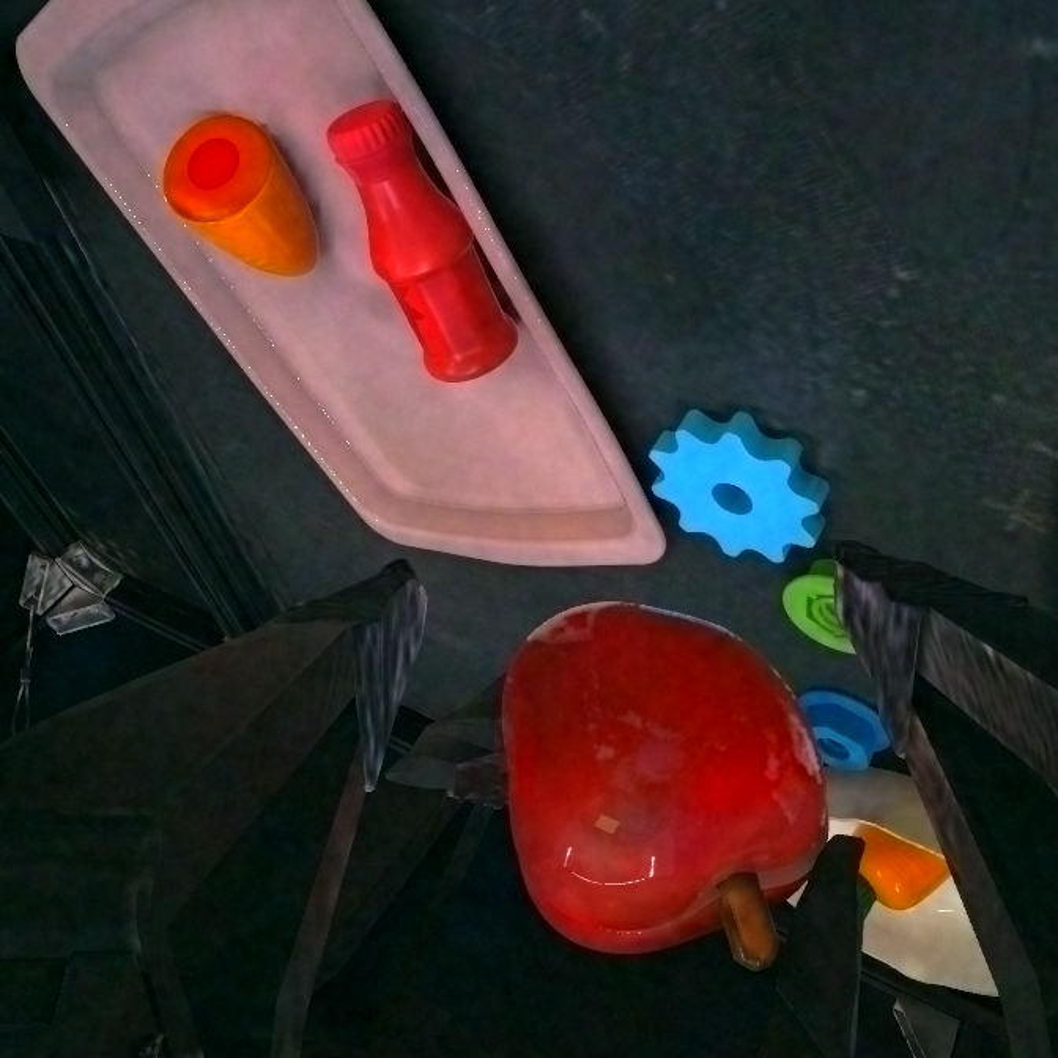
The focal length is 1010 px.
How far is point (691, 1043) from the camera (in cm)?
47.8
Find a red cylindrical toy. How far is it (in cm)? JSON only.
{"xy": [462, 304], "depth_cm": 26.9}
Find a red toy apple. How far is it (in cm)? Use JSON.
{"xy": [627, 726], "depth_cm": 14.9}
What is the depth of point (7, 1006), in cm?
7.0
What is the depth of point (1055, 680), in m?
0.095
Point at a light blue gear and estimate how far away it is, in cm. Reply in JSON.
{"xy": [707, 482], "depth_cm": 29.2}
